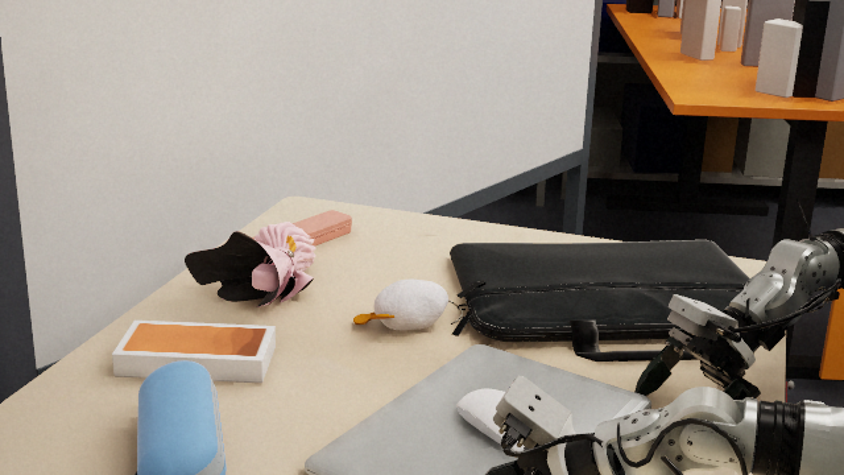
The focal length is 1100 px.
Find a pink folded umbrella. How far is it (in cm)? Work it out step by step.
Position in the image: (284, 265)
Edges: (194, 279), (314, 256)
Apparent size = √((314 − 194)² + (279 − 256)²) = 122 px
Actual size ≈ 16.3 cm
Depth = focal length × actual size / apparent size = 1100 × 16.3 / 122 = 147.0 cm
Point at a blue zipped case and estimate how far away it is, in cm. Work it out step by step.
Position in the image: (176, 424)
Edges: (138, 417), (220, 417)
Apparent size = 220 − 138 = 82 px
Actual size ≈ 7.6 cm
Depth = focal length × actual size / apparent size = 1100 × 7.6 / 82 = 102.0 cm
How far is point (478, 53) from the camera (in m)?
2.42
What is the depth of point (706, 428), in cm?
85.2
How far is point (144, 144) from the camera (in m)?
1.74
